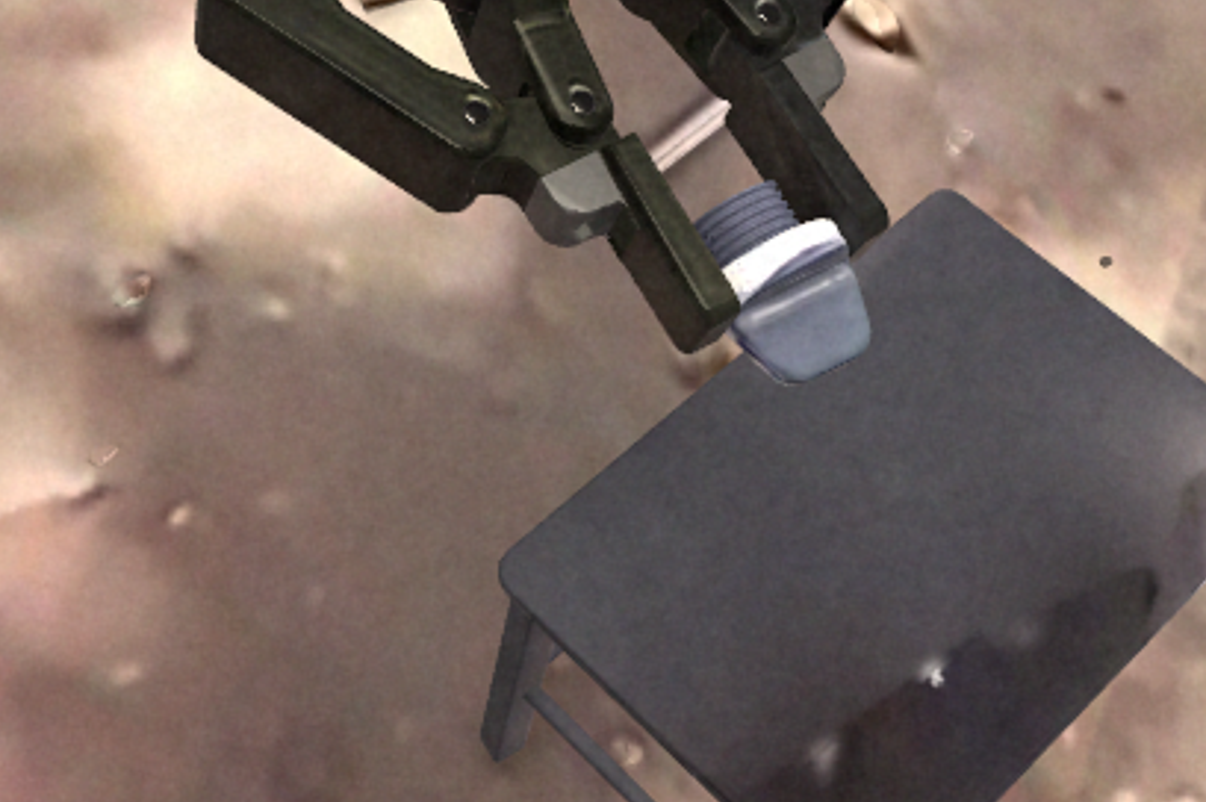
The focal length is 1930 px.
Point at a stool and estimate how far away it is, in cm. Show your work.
Pixel: (759, 623)
Endpoints: (706, 383), (1029, 766)
Apparent size = √((1029 - 706)² + (766 - 383)²) = 501 px
Actual size ≈ 19.0 cm
Distance from the camera = focal length · actual size / apparent size = 1930 · 19.0 / 501 = 73.2 cm
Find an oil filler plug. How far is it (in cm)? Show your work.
Pixel: (809, 322)
Endpoints: (755, 186), (813, 379)
Apparent size = √((813 - 755)² + (379 - 186)²) = 202 px
Actual size ≈ 3.7 cm
Distance from the camera = focal length · actual size / apparent size = 1930 · 3.7 / 202 = 35.4 cm
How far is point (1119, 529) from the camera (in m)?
0.729
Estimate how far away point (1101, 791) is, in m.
0.885
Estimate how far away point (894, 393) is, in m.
0.757
